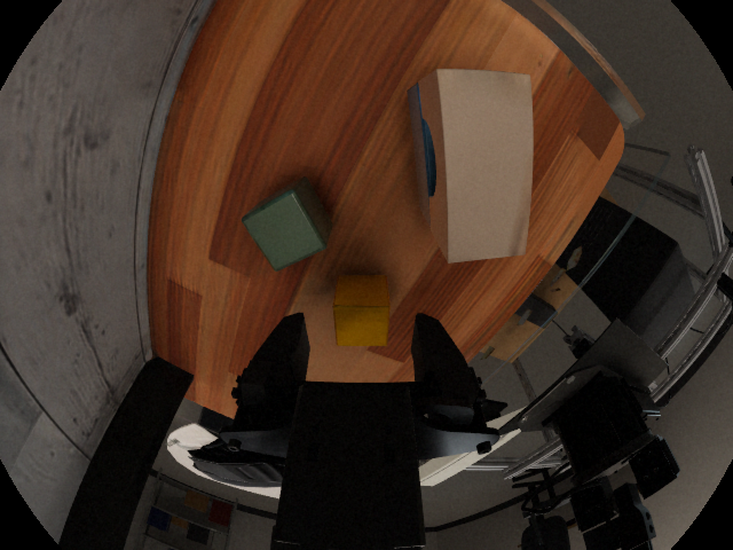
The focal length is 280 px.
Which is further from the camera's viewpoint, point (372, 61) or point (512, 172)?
point (372, 61)

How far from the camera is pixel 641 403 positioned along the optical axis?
178mm

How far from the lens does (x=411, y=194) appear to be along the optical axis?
13.7cm

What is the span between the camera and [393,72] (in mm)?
106

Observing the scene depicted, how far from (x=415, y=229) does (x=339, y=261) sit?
4.5 centimetres

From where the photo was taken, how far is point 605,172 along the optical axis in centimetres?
12.3

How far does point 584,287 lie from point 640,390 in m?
0.202

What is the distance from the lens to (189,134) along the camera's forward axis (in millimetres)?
117

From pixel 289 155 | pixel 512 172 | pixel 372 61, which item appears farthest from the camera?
pixel 289 155

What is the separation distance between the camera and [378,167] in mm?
130

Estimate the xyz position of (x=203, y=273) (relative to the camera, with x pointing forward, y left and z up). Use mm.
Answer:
(161, 105, 1)

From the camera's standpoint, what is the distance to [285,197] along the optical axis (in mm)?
109

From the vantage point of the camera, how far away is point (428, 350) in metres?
0.112

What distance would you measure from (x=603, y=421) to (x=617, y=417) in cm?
1.7

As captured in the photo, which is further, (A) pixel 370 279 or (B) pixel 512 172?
(A) pixel 370 279

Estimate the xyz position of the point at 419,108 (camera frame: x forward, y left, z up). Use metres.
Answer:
(0.091, -0.020, 0.062)
